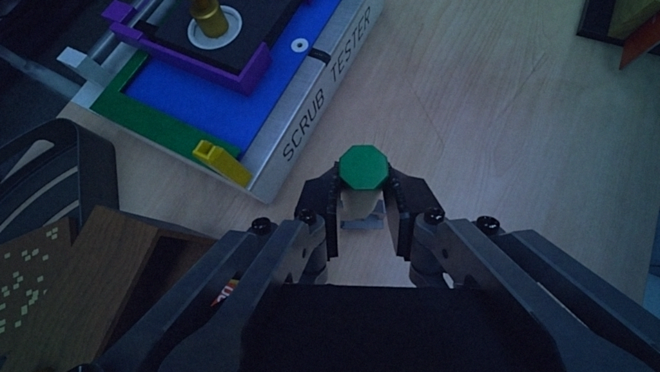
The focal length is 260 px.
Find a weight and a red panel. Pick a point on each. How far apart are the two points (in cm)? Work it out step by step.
Weight: at (216, 20), depth ≈ 20.7 cm
Red panel: at (642, 33), depth ≈ 23.9 cm
Gap in the image plane ≈ 38.3 cm
Depth gap = 23.9 − 20.7 = 3.2 cm
Total distance = √(gap in the image plane² + depth gap²) = √(38.3² + 3.2²) = 38.4 cm
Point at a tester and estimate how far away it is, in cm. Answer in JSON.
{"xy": [265, 18], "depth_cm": 21.7}
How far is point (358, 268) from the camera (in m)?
0.225
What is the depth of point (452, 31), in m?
0.291
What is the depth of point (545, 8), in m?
0.289
